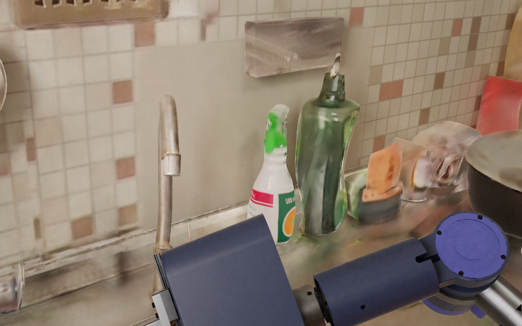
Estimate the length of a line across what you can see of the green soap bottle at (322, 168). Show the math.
Physical span ≈ 26.0 cm
Opposite edges: (314, 235), (334, 75)
Apparent span = √((334 - 314)² + (235 - 75)²) = 161 px
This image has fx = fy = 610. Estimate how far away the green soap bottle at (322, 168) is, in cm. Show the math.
Distance from the camera = focal length · physical span / apparent span = 610 · 26.0 / 161 = 98.5 cm
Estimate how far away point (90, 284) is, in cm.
82.9
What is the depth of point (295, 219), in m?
1.040
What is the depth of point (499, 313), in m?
0.473
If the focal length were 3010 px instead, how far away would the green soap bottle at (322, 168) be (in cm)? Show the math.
Distance from the camera = focal length · physical span / apparent span = 3010 · 26.0 / 161 = 486.1 cm
